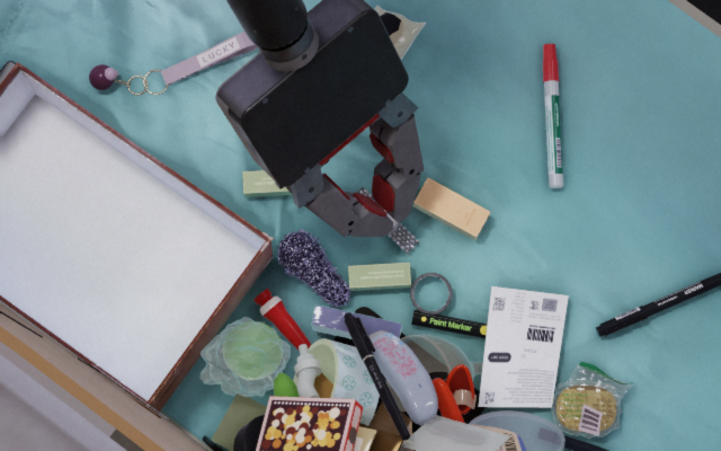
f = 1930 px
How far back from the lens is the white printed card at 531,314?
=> 1.78 m
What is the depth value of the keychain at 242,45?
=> 1.82 m
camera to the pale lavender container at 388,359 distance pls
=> 1.70 m
